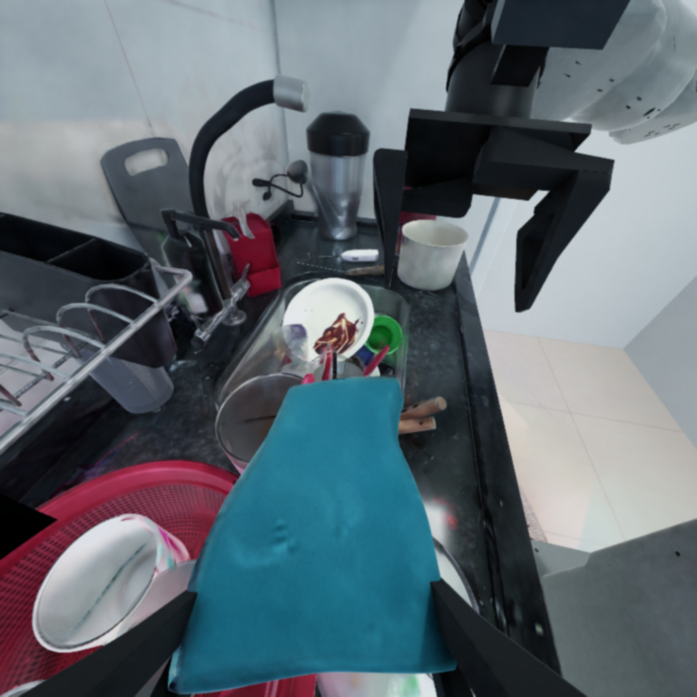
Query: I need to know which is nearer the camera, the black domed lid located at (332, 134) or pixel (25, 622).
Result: It looks like pixel (25, 622) is nearer.
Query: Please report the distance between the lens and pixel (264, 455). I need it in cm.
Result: Somewhere near 12.2 centimetres.
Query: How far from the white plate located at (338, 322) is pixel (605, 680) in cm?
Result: It comes to 66.0 centimetres.
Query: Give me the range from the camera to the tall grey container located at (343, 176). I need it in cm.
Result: That's 76.2 centimetres.
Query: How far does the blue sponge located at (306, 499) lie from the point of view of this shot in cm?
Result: About 10.6 centimetres.
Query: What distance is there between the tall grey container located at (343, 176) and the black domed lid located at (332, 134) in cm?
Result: Estimated: 9.6 centimetres.
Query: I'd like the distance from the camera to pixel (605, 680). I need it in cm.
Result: Roughly 31.1 centimetres from the viewpoint.
